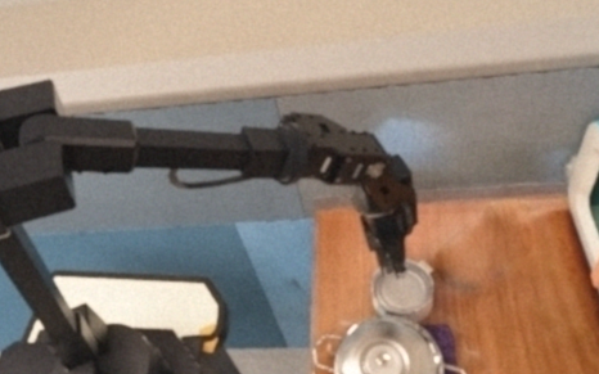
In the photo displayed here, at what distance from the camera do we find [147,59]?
226.1 cm

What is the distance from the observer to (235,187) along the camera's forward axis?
68.1 centimetres

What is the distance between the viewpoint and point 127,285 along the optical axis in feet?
2.29

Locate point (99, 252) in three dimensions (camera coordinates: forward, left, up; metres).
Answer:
(0.822, 0.304, -0.099)

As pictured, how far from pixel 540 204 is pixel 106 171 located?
51.7cm

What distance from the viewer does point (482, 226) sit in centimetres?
65.2

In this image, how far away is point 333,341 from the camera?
23.35 inches

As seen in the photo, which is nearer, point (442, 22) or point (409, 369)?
point (409, 369)

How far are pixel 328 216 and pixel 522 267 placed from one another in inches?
9.20

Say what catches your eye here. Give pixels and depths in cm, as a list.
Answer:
- silver pot [411,325]: 55.6 cm

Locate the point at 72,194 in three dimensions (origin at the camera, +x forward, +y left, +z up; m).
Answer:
(0.314, 0.132, -0.004)

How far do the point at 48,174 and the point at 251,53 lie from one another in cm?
32.4

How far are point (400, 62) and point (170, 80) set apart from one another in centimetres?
24.0

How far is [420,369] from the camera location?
0.52 m

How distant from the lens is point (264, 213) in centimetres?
72.4

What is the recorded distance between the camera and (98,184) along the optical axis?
27.16 inches

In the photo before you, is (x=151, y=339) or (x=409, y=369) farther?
(x=151, y=339)

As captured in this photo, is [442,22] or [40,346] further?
[442,22]
